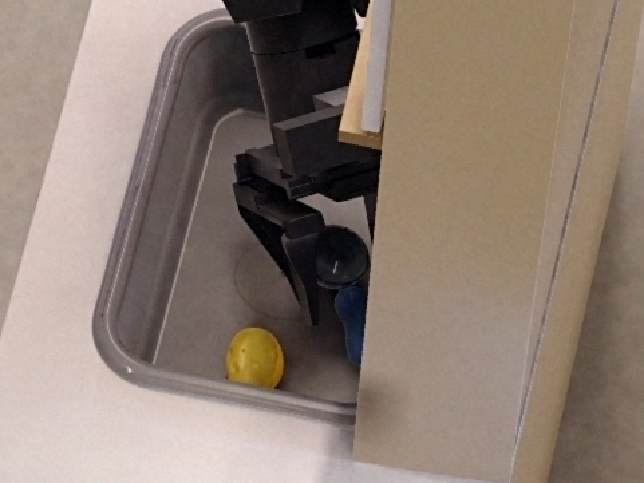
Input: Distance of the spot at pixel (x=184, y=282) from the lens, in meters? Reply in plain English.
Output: The spot at pixel (x=184, y=282) appears at a camera distance of 3.53 metres.
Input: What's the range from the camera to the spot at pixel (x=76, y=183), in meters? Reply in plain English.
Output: In camera coordinates, the spot at pixel (x=76, y=183) has a depth of 3.50 metres.
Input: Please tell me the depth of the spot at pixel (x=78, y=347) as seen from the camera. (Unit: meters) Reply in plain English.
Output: Seen from the camera, the spot at pixel (x=78, y=347) lies at a depth of 3.44 metres.
